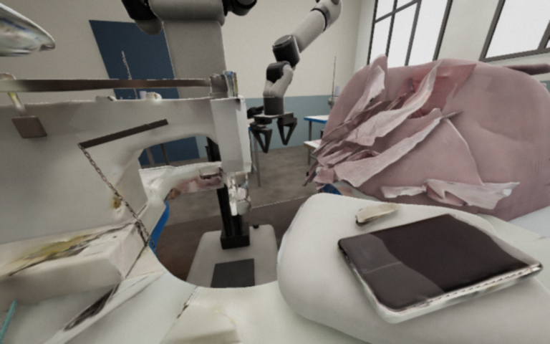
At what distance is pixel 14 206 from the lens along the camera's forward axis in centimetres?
26.8

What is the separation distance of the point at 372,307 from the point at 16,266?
0.432 m

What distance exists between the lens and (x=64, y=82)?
0.798 ft

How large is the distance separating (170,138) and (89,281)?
0.237 m

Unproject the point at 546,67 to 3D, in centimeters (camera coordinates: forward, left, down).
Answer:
(40.2, -62.6, -24.0)

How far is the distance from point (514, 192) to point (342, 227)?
1.486ft

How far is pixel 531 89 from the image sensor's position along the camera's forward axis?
378 mm

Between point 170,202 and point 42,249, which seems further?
point 170,202

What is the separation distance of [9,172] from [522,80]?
96.4cm

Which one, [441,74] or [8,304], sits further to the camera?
[441,74]

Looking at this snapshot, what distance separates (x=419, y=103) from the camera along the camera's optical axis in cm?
43.1

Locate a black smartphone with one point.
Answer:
(427, 262)

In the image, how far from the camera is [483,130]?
15.58 inches

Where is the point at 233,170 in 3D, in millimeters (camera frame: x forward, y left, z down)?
(322, 77, -2)

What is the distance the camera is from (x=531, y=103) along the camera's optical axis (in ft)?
1.236

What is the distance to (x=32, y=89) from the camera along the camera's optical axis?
0.778ft

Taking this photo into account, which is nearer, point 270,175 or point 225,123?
point 225,123

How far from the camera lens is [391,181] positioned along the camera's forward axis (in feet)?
1.352
